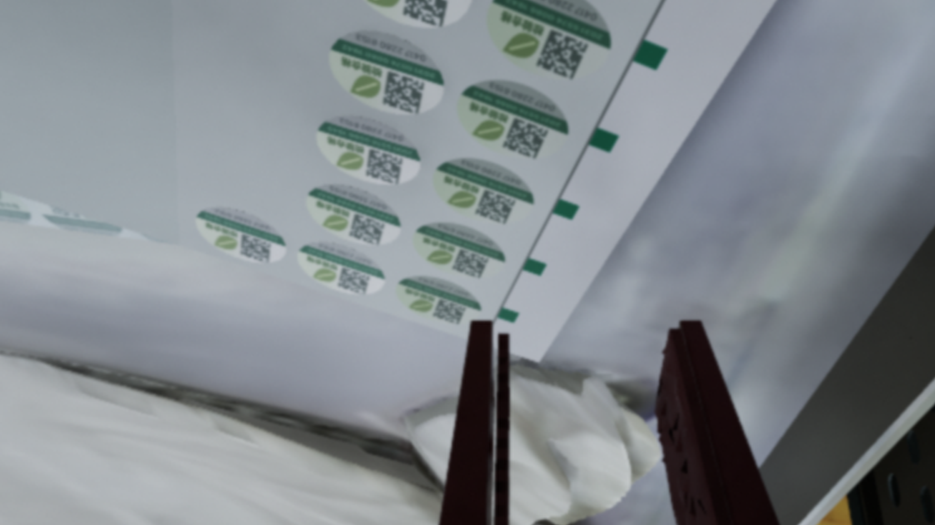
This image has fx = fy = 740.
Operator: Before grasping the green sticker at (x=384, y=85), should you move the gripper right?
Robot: no
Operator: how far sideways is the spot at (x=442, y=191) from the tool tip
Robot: left: 2.9 cm
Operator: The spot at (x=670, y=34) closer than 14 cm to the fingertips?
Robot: yes
